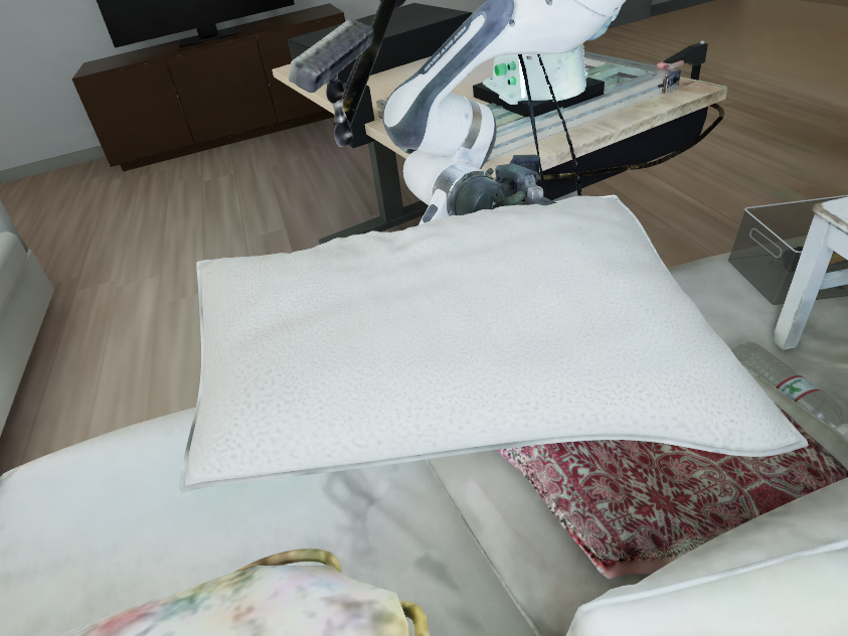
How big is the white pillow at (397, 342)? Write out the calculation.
Real size ≈ 51.1 cm
Endpoints: (201, 355), (709, 324)
Size in pixels = √((709 - 201)² + (355 - 324)²) = 509 px
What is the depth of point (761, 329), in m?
1.074
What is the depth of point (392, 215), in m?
2.259
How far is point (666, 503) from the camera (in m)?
0.740
